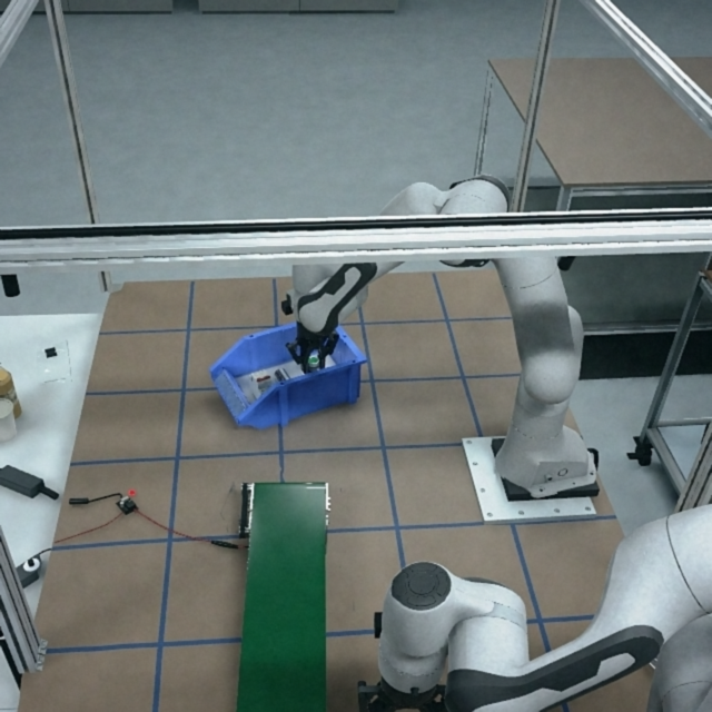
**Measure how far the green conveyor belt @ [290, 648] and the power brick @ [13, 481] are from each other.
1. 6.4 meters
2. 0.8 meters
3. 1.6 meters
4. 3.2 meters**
2

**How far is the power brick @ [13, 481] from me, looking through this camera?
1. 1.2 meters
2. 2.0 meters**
2

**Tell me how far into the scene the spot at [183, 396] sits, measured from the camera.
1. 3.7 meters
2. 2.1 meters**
2

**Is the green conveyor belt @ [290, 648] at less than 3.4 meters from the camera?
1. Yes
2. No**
1

